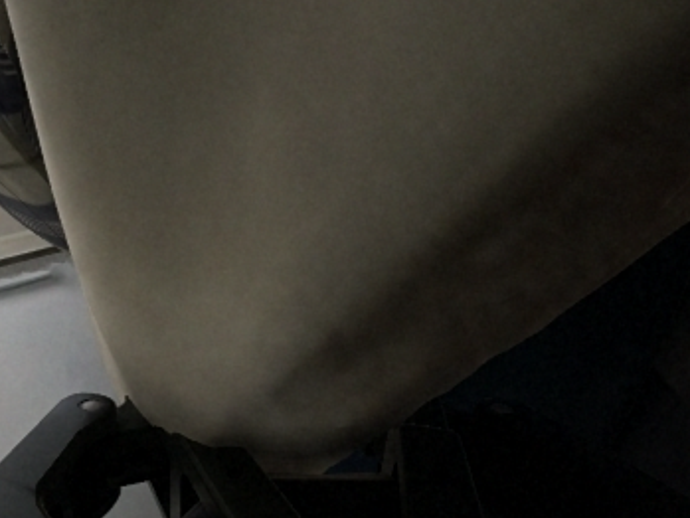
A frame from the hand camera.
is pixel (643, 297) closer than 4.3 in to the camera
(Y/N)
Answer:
N
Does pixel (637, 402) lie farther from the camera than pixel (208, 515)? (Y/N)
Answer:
Y
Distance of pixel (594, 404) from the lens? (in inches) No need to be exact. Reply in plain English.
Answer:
I'd estimate 8 in.
